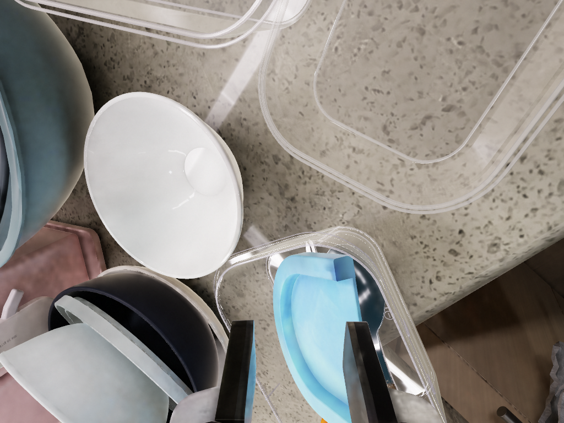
In three-dimensional space, how far apart are the white bowl located at <156, 171> and the spot at pixel <129, 348>?
13.3 centimetres

Hey, which is nearer the camera, the white bowl located at <156, 171> or the clear tub located at <395, 116>?
the clear tub

Identify the one closer to the camera: the spot at pixel <92, 227> or the spot at pixel <16, 365>.
the spot at pixel <16, 365>

